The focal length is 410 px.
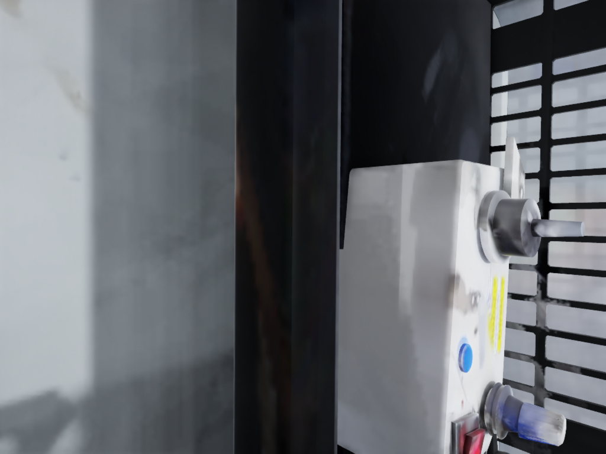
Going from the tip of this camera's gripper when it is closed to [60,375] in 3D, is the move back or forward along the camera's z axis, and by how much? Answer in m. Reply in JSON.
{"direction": "forward", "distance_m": 0.046}

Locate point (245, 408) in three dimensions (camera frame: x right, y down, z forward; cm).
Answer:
(-1.1, 3.4, 7.8)

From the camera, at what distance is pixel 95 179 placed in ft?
0.469

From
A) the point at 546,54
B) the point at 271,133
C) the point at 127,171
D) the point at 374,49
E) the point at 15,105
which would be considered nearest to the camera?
the point at 271,133

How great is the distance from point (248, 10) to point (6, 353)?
12.3 cm

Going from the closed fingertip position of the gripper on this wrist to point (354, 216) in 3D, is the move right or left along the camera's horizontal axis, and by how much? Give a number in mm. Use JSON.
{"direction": "right", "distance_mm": 22}

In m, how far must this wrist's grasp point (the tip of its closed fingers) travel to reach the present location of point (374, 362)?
0.101

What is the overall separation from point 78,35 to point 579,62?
1.463ft

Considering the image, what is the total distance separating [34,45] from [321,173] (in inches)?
4.49

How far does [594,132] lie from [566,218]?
0.280 ft

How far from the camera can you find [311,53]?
71 millimetres

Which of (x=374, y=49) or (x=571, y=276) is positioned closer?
(x=374, y=49)

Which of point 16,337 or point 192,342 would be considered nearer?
point 16,337

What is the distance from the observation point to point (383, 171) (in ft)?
0.638

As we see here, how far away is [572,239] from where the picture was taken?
0.306 m

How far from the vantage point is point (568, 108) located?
0.306m

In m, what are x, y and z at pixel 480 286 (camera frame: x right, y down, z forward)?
(0.078, 0.026, 0.183)

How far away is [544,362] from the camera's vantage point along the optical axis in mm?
320

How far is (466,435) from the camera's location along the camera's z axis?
0.165 metres

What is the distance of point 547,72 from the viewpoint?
0.316 meters

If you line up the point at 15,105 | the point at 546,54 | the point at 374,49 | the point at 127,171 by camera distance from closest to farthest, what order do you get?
the point at 15,105, the point at 127,171, the point at 374,49, the point at 546,54

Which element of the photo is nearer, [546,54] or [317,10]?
[317,10]

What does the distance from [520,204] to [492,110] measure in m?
0.271

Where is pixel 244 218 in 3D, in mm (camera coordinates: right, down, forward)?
(-11, -2, 77)

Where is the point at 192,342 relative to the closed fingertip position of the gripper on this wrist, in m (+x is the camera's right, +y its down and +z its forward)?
(-0.049, -0.007, 0.081)

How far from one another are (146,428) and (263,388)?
110 millimetres

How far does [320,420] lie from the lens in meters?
0.074
